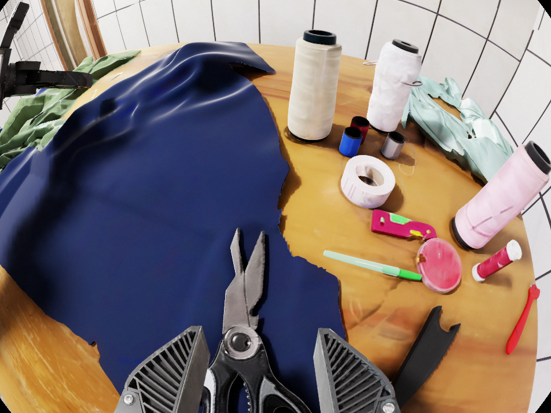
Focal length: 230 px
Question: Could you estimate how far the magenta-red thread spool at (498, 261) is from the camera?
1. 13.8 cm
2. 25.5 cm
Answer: 1

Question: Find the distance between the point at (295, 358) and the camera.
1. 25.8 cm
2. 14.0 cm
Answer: 2

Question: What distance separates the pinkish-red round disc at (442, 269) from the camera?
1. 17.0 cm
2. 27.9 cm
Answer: 1

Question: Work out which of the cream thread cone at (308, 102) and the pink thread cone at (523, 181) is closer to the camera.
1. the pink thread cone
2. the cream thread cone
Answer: 1

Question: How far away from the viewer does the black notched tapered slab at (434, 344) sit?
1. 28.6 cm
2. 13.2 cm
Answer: 2

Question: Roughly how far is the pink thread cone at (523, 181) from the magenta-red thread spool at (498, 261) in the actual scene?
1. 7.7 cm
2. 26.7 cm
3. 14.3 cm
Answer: 1

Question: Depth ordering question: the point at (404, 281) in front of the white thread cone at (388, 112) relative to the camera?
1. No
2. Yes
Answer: 2

